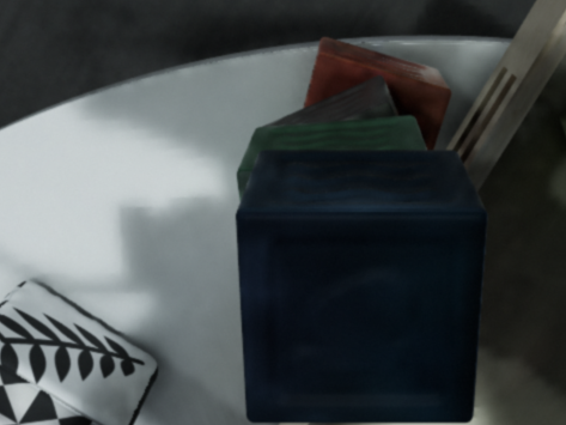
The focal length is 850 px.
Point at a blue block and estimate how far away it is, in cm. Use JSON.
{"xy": [320, 273], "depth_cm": 18.4}
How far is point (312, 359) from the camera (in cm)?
19.2
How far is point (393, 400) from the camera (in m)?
0.196
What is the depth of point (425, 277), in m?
0.184
